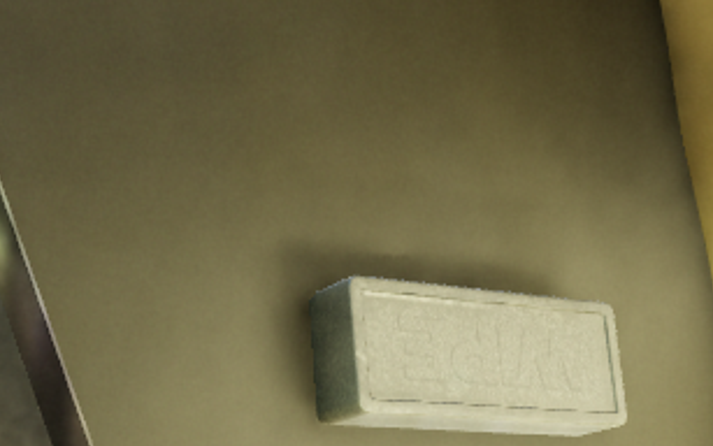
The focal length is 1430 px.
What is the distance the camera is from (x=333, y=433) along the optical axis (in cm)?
51.9

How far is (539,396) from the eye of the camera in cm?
53.8

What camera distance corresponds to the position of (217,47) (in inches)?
21.14

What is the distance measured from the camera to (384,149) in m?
0.567

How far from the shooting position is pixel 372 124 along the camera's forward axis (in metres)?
0.567

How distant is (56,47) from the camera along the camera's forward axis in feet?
1.643

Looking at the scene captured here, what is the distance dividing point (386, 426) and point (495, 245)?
10.1 cm

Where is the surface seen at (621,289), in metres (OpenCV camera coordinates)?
(0.115, 0.029, 0.617)

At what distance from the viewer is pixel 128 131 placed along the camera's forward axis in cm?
50.7

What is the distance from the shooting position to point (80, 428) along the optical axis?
47.0 centimetres

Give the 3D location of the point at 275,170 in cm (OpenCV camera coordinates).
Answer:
(-3.0, -1.9, 53.6)

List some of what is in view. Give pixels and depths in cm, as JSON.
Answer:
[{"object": "grey long block", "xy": [556, 379], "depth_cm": 54.4}]

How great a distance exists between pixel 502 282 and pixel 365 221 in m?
0.068
